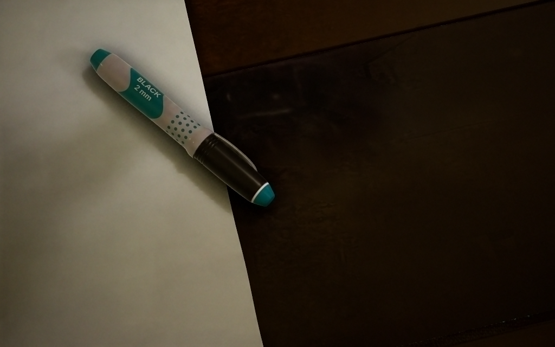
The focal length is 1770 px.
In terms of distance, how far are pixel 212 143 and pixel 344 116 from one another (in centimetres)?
8.5

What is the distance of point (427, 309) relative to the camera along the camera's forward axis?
103.0 cm

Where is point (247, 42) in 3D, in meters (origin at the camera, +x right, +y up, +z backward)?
(-0.018, 0.080, -1.076)

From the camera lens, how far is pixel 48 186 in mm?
1044

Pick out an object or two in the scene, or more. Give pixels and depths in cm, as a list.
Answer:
- marker [185, 126]: 103.8 cm

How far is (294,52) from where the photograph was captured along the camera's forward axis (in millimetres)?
1074

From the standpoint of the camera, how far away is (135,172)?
104.8 centimetres

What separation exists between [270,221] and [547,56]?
19.8cm

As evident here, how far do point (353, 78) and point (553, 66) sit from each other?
0.400ft

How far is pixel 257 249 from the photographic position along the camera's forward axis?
103.8 cm

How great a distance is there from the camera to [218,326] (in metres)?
1.02

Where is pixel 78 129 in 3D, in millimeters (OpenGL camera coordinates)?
(-118, 26, -1054)

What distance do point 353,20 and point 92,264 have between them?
21.8 centimetres

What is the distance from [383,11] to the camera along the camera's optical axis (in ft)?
3.56

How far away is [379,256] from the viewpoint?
3.408ft
